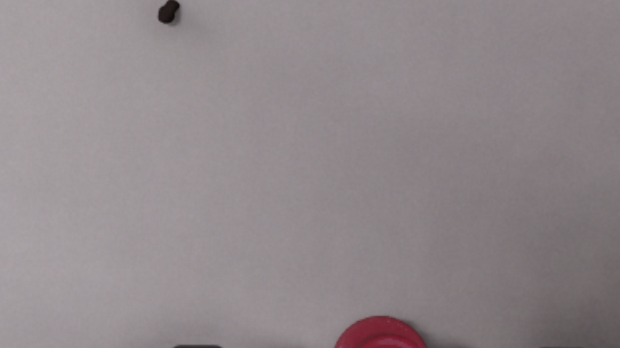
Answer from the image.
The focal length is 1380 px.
<question>what's the real distance the surface at <463, 39> to the surface at <266, 8></question>
<answer>Roughly 1.8 cm.</answer>
<question>Could you estimate how far the surface at <269, 89> is from the camera?</question>
<answer>Roughly 12.6 cm.</answer>
<question>depth of the surface at <266, 8></question>
<answer>Roughly 12.7 cm.</answer>
<question>Estimate the camera's range to the surface at <484, 201>.</question>
<answer>Roughly 12.5 cm.</answer>
<question>Need depth of the surface at <463, 39> from the camera.</question>
<answer>Roughly 12.6 cm.</answer>
